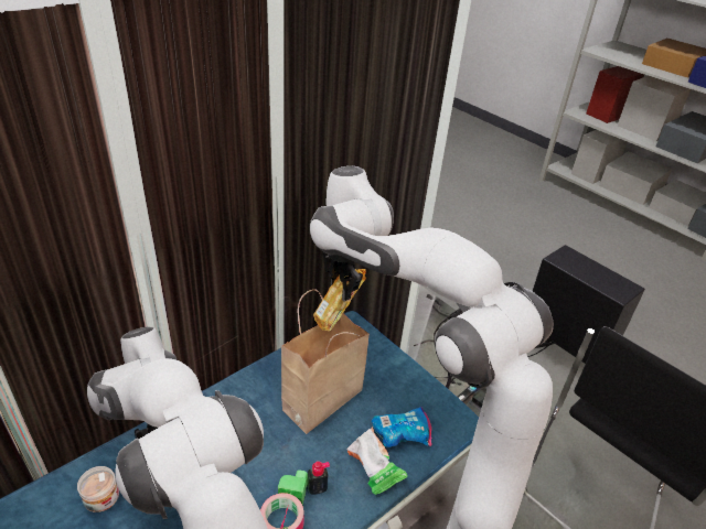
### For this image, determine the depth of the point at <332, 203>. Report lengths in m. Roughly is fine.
Roughly 1.3 m from the viewpoint.

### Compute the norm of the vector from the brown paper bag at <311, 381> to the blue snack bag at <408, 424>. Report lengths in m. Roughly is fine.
roughly 0.3 m

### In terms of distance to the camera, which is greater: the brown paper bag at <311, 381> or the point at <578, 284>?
Probably the point at <578, 284>.

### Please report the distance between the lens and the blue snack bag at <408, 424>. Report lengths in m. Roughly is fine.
Roughly 1.6 m from the viewpoint.

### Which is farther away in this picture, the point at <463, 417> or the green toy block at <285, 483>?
The point at <463, 417>, it's more distant.

